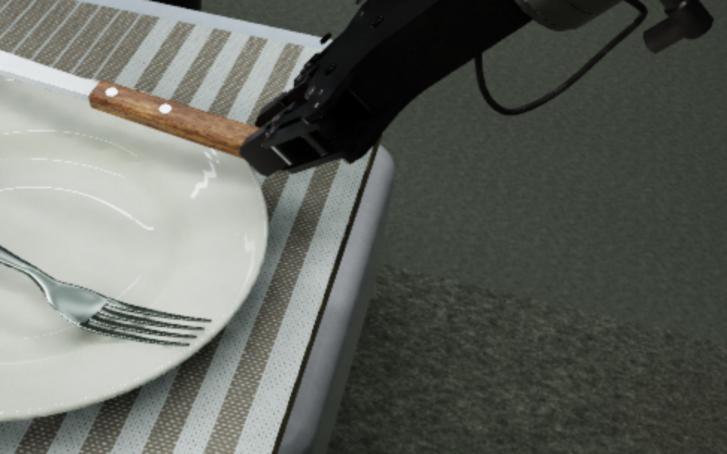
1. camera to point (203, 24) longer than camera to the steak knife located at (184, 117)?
yes
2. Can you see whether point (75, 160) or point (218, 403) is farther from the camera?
point (75, 160)
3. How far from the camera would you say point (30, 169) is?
around 49.6 cm
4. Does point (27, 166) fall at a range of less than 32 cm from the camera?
no
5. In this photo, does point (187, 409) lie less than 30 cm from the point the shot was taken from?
no
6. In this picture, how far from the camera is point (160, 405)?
around 40.9 cm
